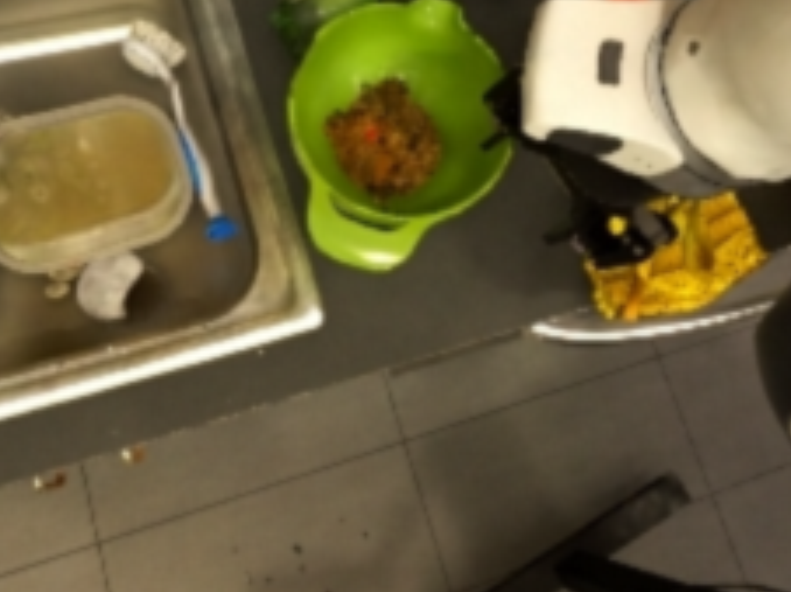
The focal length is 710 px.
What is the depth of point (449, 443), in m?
1.45
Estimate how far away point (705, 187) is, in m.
0.32
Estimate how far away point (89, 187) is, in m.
0.69
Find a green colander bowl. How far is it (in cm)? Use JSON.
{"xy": [407, 43], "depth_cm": 63.6}
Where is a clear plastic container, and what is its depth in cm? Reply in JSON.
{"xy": [131, 194], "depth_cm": 69.7}
